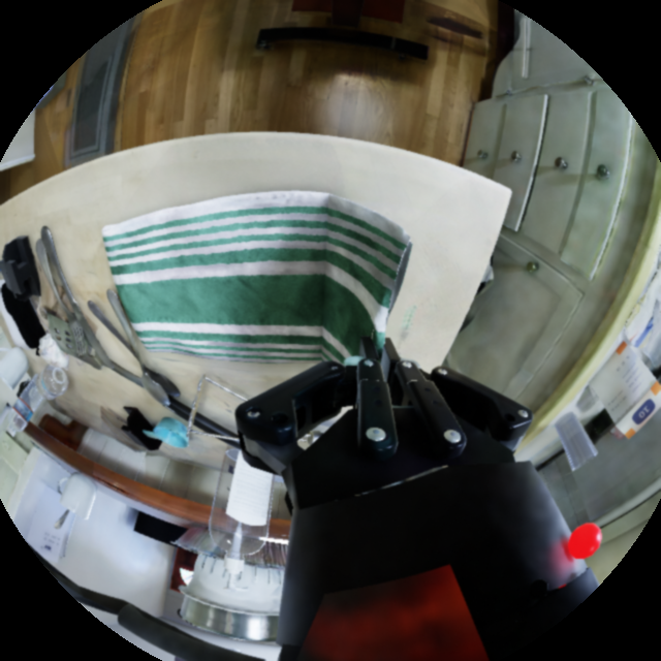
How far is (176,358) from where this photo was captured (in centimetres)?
29.2

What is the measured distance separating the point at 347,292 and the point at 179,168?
0.599 ft

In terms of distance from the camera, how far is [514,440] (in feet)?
0.268

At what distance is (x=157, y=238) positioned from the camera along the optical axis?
191 mm

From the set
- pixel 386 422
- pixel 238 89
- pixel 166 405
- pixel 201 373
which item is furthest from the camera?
pixel 238 89

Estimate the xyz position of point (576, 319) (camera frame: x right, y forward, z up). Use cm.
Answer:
(52.3, 36.3, 2.3)

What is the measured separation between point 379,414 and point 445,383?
0.167 ft

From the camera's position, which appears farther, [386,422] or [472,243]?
[472,243]

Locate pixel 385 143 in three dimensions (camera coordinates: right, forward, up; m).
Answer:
(0.220, 0.810, 0.745)

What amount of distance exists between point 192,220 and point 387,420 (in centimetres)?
21.3

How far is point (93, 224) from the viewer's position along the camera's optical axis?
178mm

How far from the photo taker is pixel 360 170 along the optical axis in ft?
0.556

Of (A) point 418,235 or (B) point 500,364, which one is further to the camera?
(B) point 500,364

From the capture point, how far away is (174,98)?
626mm

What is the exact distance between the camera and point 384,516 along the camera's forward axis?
0.118 feet

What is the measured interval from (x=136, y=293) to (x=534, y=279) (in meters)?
0.796

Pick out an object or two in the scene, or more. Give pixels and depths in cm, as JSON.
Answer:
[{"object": "long black handled utensil", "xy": [54, 321], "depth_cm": 23.4}, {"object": "green striped towel", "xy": [322, 253], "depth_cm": 20.4}, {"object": "kitchen drawer", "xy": [577, 255], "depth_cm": 35.1}, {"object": "light blue measuring scoop", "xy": [143, 434], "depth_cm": 37.6}]

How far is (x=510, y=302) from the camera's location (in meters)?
0.600
